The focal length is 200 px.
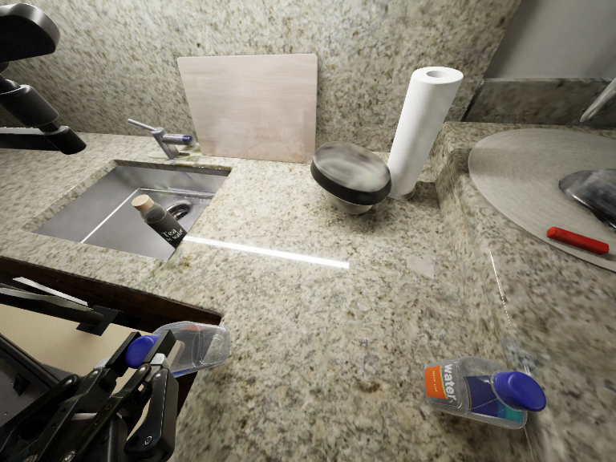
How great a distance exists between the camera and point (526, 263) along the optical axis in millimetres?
332

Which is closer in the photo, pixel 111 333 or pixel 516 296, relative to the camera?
pixel 516 296

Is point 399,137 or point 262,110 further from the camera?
point 262,110

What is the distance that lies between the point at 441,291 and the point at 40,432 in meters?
0.57

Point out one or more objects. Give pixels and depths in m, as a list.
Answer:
- water bottle (446, 390): 0.266 m
- paper towel roll (420, 133): 0.442 m
- cutting board (258, 93): 0.641 m

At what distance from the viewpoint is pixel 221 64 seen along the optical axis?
2.043 ft

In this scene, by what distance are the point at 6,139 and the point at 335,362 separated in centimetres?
60.9

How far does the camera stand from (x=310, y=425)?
0.32 m

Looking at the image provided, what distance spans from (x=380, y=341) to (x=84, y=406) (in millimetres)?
391

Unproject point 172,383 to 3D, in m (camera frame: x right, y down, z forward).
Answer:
(-0.123, 0.138, 0.184)

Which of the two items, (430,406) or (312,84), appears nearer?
(430,406)

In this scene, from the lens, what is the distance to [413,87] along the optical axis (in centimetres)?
40.0

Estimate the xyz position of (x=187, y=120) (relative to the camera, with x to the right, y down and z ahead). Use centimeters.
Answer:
(-49.1, -44.9, 82.6)

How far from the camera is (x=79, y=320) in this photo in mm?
451

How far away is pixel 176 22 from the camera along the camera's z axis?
577mm

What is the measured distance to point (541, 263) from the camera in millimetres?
331

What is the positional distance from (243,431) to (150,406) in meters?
0.24

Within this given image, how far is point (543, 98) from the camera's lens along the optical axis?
0.53m
